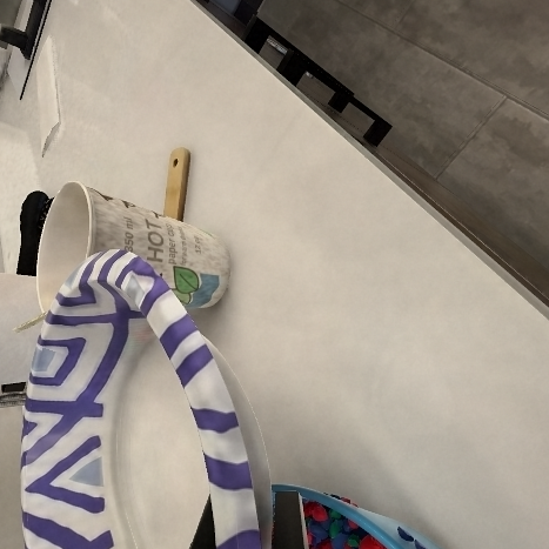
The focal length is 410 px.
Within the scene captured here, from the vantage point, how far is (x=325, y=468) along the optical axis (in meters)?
0.24

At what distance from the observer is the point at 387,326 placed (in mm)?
221

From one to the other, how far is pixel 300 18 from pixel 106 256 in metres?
1.74

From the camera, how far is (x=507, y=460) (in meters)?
0.18

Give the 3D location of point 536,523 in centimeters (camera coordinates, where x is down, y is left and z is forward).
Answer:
(10.0, -10.6, 16.6)

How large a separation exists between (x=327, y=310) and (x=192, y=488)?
0.13 metres

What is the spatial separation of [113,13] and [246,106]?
37.6 cm

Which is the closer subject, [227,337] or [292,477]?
[292,477]

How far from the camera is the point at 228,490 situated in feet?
0.27

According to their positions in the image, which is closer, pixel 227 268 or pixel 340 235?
pixel 340 235

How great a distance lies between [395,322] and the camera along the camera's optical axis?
0.22m

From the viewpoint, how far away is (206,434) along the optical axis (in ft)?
0.28

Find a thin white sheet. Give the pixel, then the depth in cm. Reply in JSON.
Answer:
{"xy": [49, 100], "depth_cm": 69.2}

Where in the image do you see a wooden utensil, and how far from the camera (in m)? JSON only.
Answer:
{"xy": [180, 180], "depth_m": 0.371}

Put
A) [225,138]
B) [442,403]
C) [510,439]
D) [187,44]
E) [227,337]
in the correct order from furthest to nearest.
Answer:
[187,44], [225,138], [227,337], [442,403], [510,439]

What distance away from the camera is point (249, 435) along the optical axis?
111 millimetres

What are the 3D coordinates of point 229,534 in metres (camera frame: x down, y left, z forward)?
(0.050, 0.009, 0.081)

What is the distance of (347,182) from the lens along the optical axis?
251 millimetres

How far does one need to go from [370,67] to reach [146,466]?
1406mm
